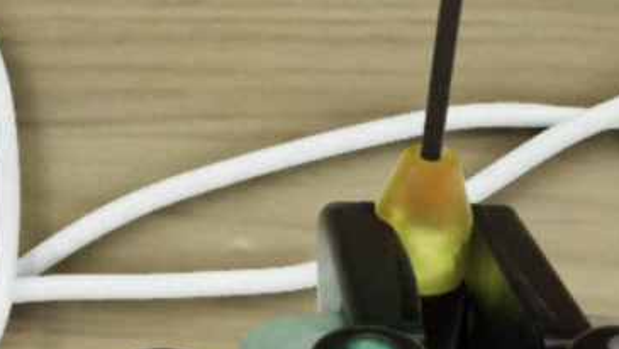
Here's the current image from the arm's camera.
Q: Estimate the true distance between the small yellow screwdriver at column 434, row 227 and the spot at pixel column 440, row 63.
1. 0.005 m
2. 0.010 m
3. 0.020 m
A: 3
Q: Is the small yellow screwdriver at column 434, row 227 or is the spot at pixel column 56, row 227 the farther one from the camera?
1. the small yellow screwdriver at column 434, row 227
2. the spot at pixel column 56, row 227
A: 2
Q: Let me check the distance from the spot at pixel column 56, row 227 to the spot at pixel column 419, row 73.
1. 0.211 m
2. 0.101 m
A: 2
Q: What's the extra depth of the spot at pixel column 545, row 141 beyond the spot at pixel column 406, row 285?
1. 0.199 m
2. 0.107 m
3. 0.371 m
4. 0.057 m
A: 1
Q: Estimate, in the real 3D scene, the distance from the spot at pixel column 189, row 346 to the spot at pixel column 536, row 332.
1. 0.223 m
2. 0.083 m
3. 0.051 m
4. 0.136 m
A: 1
Q: From the camera, how far is the spot at pixel column 536, row 332?
1. 0.074 m
2. 0.142 m
A: 2
